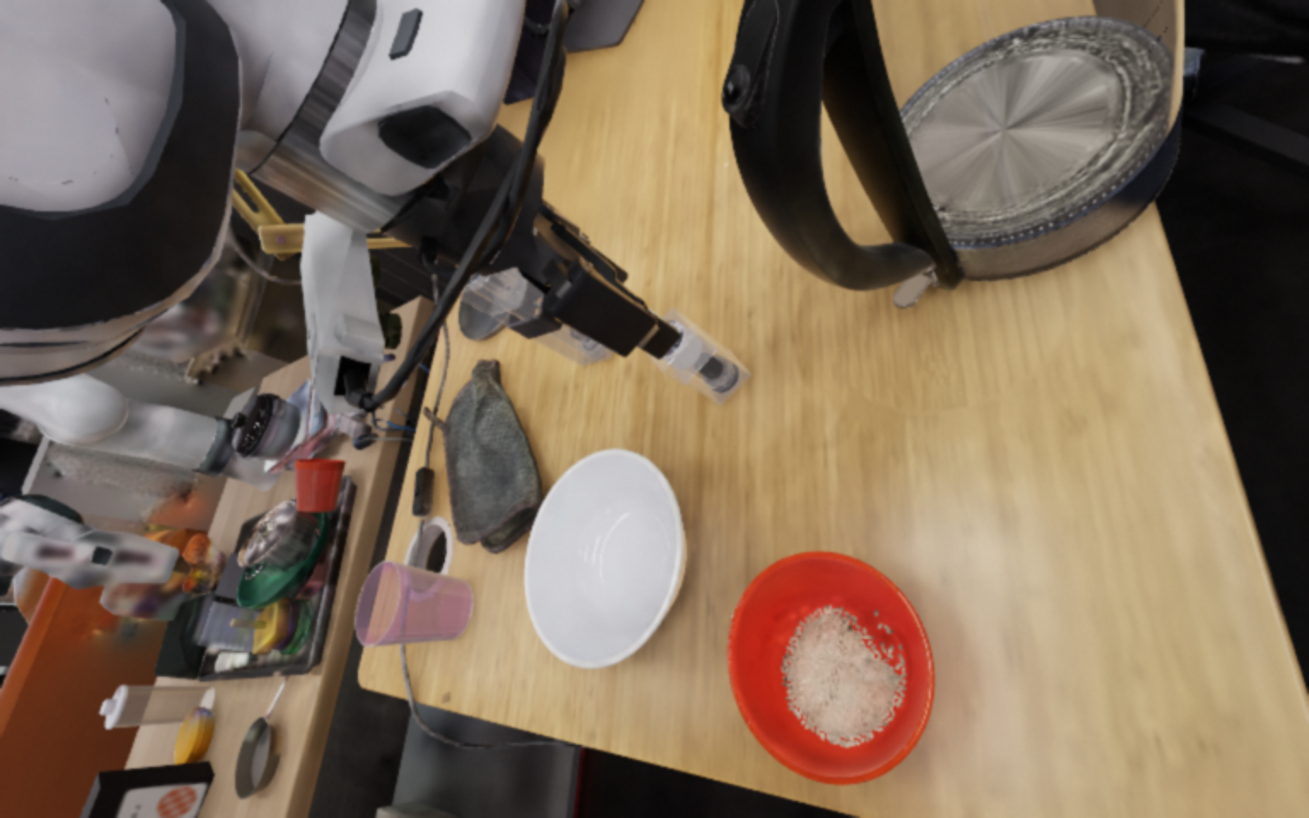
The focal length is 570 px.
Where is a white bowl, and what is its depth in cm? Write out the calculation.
Position in the image: (631, 554)
Opposite edges: (605, 449), (605, 666)
Apparent span = 666 - 449 = 217 px
True span ≈ 15.6 cm
Distance from the camera = focal length · true span / apparent span = 570 · 15.6 / 217 = 41.0 cm
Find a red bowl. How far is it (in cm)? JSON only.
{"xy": [808, 585], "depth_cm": 33.8}
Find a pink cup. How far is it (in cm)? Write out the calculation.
Position in the image: (449, 607)
Opposite edges: (357, 604), (473, 604)
Apparent span = 473 - 357 = 116 px
True span ≈ 10.6 cm
Distance from the camera = focal length · true span / apparent span = 570 · 10.6 / 116 = 52.1 cm
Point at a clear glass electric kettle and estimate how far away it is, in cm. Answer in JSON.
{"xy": [975, 162], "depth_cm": 27.1}
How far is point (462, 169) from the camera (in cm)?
24.4
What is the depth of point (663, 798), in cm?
119.9
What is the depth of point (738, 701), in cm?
31.0
